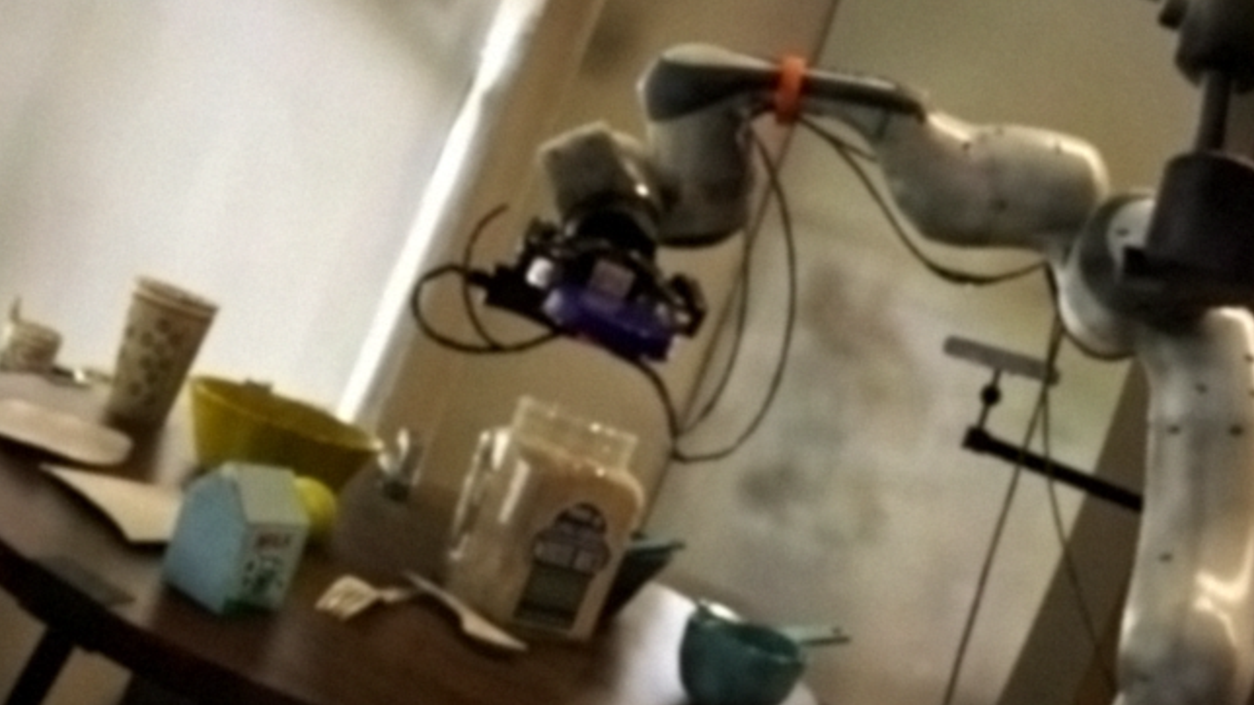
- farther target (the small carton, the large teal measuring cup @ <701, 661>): large teal measuring cup
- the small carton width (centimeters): 7.0
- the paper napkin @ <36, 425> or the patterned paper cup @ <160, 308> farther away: patterned paper cup
